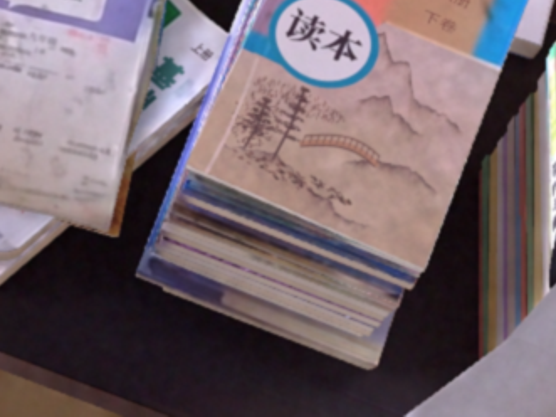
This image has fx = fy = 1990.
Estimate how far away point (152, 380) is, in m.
1.629
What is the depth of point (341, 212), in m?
1.429
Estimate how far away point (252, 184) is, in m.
1.431
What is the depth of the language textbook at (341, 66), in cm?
146.6
